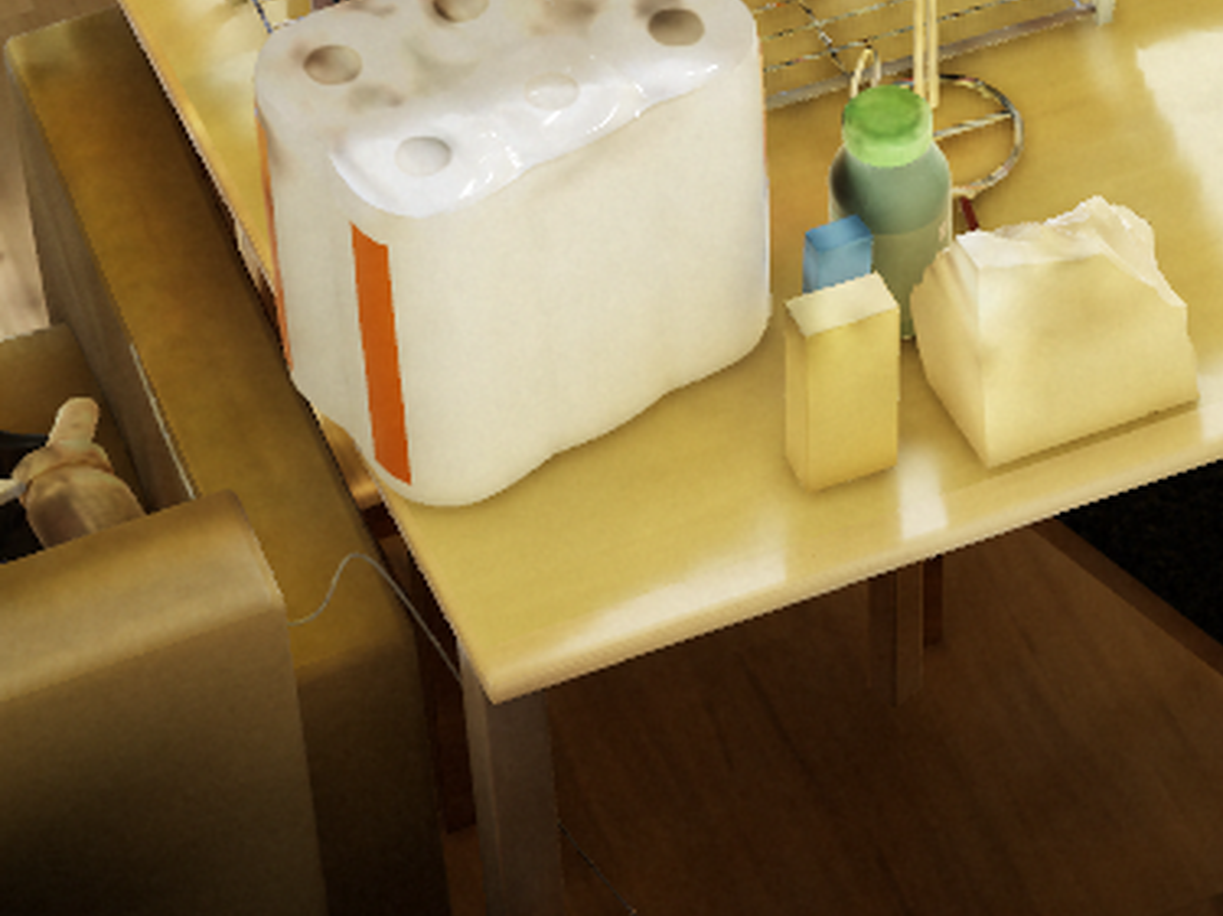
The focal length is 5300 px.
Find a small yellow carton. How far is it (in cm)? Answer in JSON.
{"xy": [843, 441], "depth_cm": 373.3}
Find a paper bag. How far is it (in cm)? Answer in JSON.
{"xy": [1022, 301], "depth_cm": 366.3}
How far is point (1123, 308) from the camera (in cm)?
371.1
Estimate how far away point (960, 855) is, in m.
4.467
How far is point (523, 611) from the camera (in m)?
3.685
